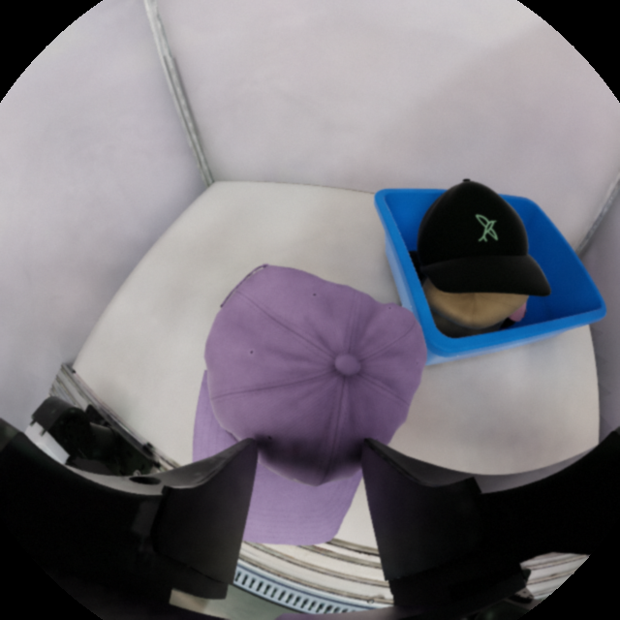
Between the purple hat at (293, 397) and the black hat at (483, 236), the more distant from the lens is the black hat.
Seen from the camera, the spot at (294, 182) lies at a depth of 704 mm.
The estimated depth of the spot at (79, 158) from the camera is 341 mm.
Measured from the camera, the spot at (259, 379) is 133 mm away.
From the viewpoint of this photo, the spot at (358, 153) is 558 mm away.
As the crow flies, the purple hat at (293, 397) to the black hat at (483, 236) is 317 mm.
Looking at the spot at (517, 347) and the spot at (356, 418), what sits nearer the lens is the spot at (356, 418).
